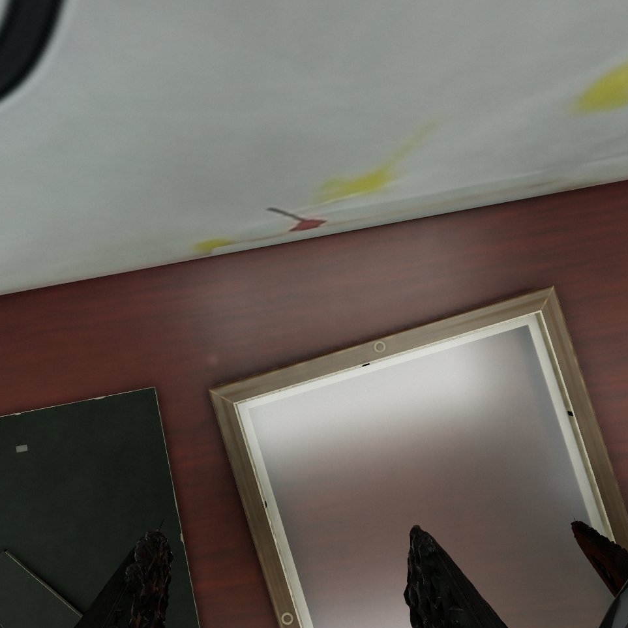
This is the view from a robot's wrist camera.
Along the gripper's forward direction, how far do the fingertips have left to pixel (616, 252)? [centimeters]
approximately 23.1 cm
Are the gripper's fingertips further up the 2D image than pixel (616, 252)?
no
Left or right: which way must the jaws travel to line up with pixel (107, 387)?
left
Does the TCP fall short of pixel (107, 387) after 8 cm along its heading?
yes
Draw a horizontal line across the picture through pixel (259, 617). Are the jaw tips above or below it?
above
